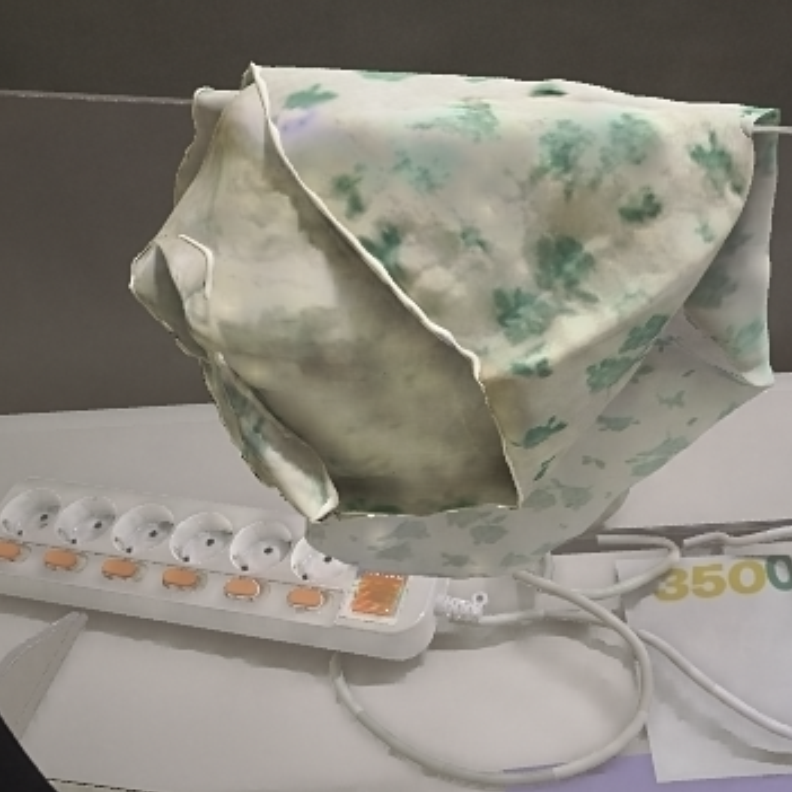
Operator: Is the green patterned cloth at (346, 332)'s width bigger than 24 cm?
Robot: No.
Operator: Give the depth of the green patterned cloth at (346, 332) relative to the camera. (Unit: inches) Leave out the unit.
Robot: 8.0
